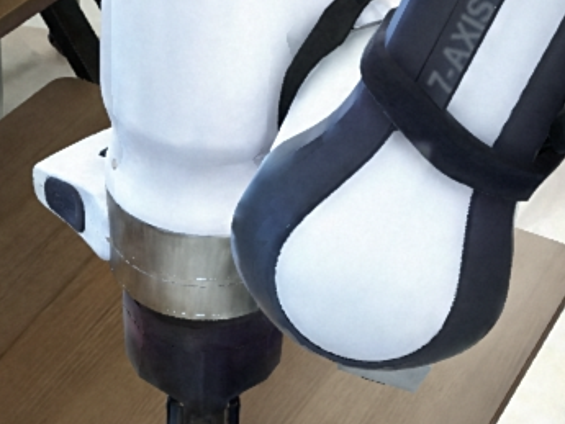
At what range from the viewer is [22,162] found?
109.0cm

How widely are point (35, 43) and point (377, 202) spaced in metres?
2.235

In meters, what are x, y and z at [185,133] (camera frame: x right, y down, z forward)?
(-0.037, -0.030, 0.575)

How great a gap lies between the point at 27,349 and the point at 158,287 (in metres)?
0.323

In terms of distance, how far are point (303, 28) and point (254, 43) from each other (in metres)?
0.021

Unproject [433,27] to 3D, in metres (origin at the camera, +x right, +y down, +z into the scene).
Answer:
(0.046, -0.057, 0.451)

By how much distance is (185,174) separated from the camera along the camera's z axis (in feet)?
1.941

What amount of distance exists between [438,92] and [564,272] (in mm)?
584

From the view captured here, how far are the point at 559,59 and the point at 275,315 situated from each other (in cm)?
13.6

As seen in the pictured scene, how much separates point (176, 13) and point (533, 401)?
1485 mm

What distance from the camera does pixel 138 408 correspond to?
2.915 ft

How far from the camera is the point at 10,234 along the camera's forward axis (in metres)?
1.020

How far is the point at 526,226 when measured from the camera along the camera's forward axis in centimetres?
227.5

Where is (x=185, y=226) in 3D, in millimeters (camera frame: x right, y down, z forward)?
(-39, 6, 603)

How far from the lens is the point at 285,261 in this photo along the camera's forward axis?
496 millimetres

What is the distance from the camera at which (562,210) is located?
2.317 metres

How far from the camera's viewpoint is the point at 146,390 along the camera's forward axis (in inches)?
35.50

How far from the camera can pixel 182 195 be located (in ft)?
1.962
